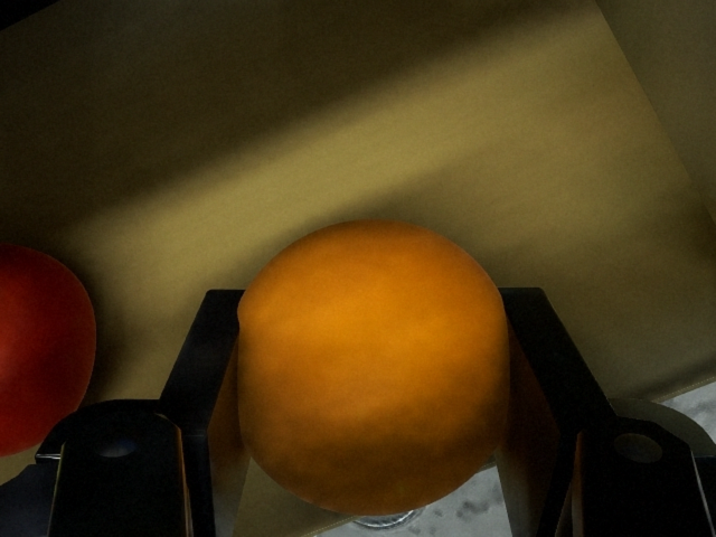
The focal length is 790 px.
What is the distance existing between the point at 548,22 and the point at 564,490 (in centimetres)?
10.4

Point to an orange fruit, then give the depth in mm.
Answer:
(349,308), 95 mm

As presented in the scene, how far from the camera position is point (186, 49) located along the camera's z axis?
17.6 cm

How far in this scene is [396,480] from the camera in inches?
3.80

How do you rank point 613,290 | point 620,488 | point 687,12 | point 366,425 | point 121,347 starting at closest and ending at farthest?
point 620,488, point 366,425, point 687,12, point 613,290, point 121,347

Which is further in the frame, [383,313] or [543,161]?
[543,161]

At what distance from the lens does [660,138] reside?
0.147 metres

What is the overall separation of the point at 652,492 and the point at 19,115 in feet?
0.539

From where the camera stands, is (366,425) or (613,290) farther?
(613,290)

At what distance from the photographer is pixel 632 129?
149 millimetres

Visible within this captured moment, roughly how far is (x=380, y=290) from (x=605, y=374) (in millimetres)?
63

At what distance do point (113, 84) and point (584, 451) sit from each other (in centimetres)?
14.3

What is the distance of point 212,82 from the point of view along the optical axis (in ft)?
0.566

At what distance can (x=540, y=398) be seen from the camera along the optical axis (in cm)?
8.9

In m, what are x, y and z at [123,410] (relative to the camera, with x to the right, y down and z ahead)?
(-0.027, 0.016, 0.090)

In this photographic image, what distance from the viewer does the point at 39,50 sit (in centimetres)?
18.5

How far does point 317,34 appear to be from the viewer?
16.9 centimetres

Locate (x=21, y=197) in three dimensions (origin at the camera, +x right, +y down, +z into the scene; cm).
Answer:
(-7.6, -1.6, 17.8)
